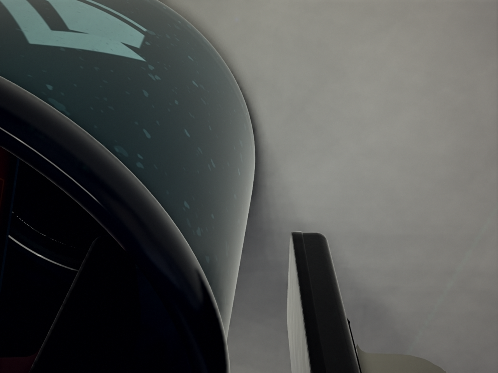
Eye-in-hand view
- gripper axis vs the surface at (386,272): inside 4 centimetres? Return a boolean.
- false
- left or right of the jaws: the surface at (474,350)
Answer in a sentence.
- Horizontally, the surface at (474,350) is offset from the gripper to the right.
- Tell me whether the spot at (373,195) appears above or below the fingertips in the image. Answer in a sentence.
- In the image, the spot at (373,195) is above the fingertips.
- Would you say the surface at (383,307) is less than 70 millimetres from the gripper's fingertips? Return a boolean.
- false
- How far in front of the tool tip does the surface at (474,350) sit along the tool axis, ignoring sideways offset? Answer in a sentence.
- To be level with the surface at (474,350), the gripper must still advance 5.6 centimetres.
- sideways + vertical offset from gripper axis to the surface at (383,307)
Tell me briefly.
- Go 5.3 centimetres to the right and 5.9 centimetres down.
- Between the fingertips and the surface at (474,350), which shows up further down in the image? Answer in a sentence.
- The surface at (474,350) is further down in the image.
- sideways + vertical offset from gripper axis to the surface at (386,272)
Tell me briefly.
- Shift 5.3 centimetres to the right and 4.4 centimetres down.
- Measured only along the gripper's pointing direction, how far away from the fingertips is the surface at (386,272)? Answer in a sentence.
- The remaining forward travel before the fingers are even with the surface at (386,272) is 5.9 centimetres.
